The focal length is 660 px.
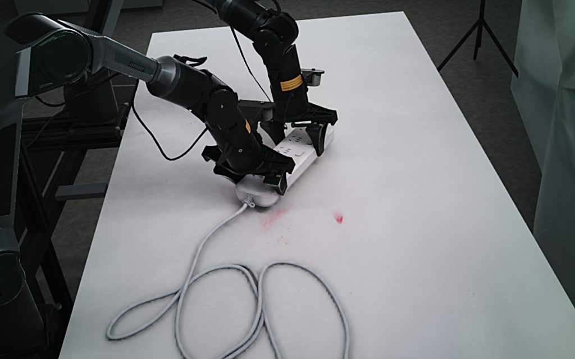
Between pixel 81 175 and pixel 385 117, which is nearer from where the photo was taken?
pixel 385 117

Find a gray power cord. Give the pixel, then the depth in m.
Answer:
(261, 303), 0.926 m

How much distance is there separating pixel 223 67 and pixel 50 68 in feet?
2.971

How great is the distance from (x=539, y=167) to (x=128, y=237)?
1.842 meters

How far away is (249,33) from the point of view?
1078 millimetres

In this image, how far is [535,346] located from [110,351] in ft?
1.818

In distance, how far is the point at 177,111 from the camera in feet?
4.716

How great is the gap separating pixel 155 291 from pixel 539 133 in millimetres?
1917

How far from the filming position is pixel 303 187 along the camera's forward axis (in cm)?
117.1

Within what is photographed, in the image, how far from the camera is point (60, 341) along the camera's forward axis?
1582 millimetres

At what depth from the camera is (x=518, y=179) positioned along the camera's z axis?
95.33 inches

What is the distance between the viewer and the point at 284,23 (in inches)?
42.29

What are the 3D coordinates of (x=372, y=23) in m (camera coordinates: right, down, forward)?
(0.228, -0.419, 1.779)

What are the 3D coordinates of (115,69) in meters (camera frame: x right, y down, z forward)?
(-0.212, -0.136, 0.816)

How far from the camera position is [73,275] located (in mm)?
2154

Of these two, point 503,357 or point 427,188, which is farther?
point 427,188

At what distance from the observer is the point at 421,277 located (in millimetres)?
962

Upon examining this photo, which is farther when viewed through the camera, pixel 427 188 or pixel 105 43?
pixel 427 188
